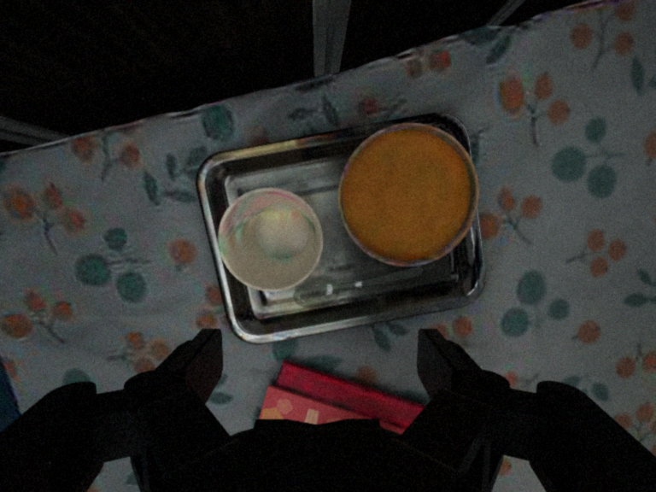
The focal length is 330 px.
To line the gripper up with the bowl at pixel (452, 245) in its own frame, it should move 11.0 cm right and 2.5 cm up.
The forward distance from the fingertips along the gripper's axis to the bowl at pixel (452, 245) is 13.4 cm.
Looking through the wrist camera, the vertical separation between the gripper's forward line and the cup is 2.3 cm up.
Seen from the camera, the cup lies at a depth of 31.9 cm.
